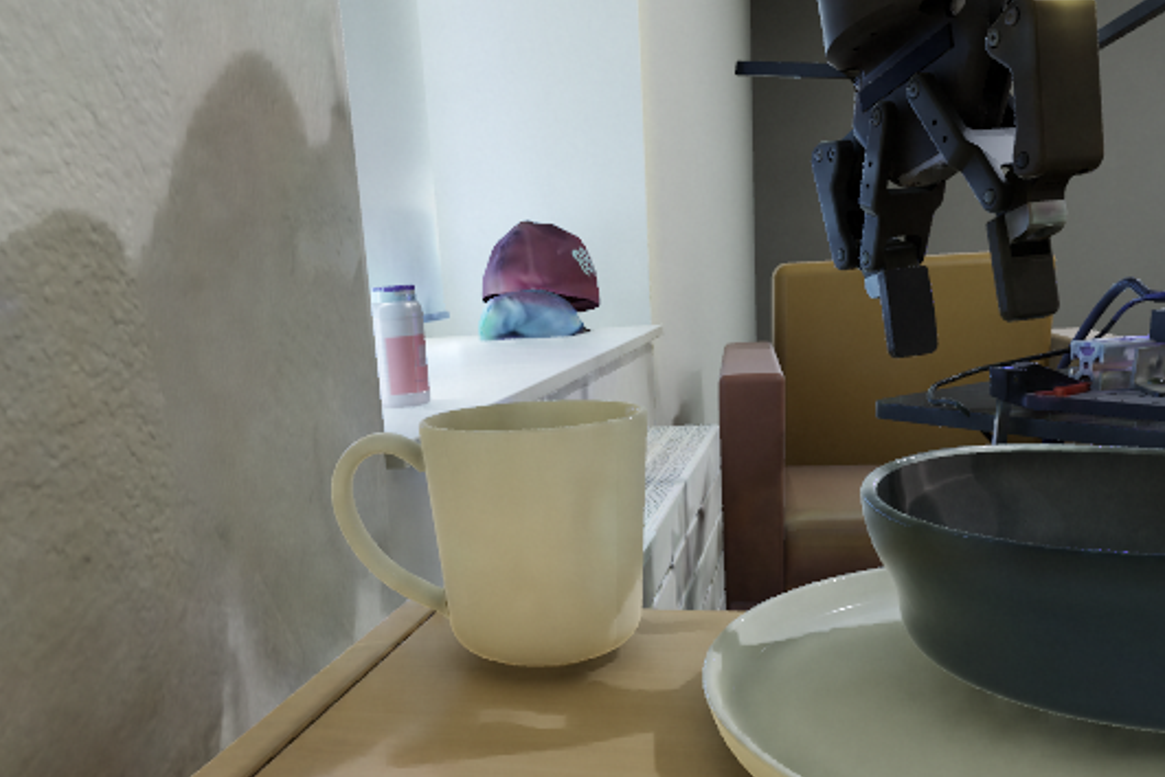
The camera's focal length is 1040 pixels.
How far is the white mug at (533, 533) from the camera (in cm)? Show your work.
Actual size ~ 12.3 cm
Endpoints: (342, 533), (644, 533)
Size in the image = 644 - 342 = 302 px
Distance = focal length * actual size / size in the image = 1040 * 12.3 / 302 = 42.4 cm
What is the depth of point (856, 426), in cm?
222.9
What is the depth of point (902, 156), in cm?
42.3
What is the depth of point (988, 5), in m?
0.381
